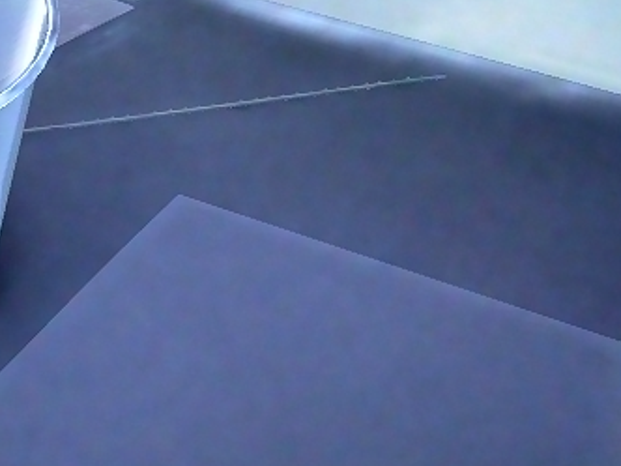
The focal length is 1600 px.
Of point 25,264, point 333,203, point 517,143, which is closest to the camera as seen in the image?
point 25,264

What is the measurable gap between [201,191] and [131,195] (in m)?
0.013

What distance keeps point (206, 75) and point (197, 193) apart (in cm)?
3.7

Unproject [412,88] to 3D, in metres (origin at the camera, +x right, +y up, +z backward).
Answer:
(0.021, 0.029, -0.324)

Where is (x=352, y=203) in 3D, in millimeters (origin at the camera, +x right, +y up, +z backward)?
(8, 6, -294)

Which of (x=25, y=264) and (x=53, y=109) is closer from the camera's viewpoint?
(x=25, y=264)

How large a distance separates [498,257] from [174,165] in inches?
2.44

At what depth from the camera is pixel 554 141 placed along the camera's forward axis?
1.034 ft

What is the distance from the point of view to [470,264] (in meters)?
0.284

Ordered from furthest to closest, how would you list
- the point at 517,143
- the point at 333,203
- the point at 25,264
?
the point at 517,143
the point at 333,203
the point at 25,264

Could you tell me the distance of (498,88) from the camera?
32.7 cm

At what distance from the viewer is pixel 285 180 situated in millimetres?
297

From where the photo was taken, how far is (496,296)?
27.8 cm

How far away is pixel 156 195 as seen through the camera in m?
0.289

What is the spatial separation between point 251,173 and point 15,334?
2.36 inches

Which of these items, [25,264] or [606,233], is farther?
[606,233]

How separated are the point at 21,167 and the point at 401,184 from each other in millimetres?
70

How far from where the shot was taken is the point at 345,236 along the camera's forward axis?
0.939 ft

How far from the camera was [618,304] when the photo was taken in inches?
11.03

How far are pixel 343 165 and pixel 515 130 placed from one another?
3.8 cm

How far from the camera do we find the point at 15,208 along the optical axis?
282 millimetres

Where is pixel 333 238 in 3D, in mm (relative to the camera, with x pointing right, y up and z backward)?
(4, -1, -285)

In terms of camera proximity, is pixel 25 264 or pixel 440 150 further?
pixel 440 150
